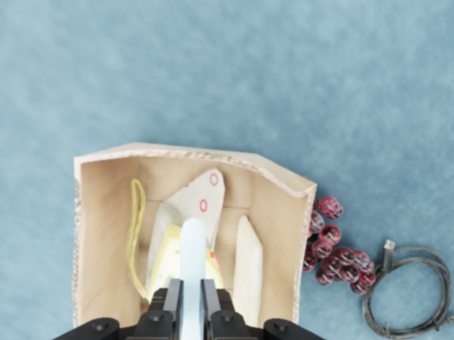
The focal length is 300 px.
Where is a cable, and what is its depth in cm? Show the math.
Location: (442, 309)
Opposite edges: (363, 301), (449, 273)
Size in the image = sqrt((449 - 363)^2 + (301 - 273)^2) = 90 px
Real size ≈ 10.8 cm
Depth = focal length * real size / size in the image = 300 * 10.8 / 90 = 36.0 cm
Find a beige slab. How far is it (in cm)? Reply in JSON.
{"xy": [251, 303], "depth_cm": 25.9}
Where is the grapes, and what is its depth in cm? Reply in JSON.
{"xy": [352, 266], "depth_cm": 31.9}
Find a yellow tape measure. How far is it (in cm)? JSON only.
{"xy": [169, 249], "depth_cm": 26.7}
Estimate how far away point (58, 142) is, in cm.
31.4
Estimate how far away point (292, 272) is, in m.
0.190
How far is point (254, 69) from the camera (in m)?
0.305
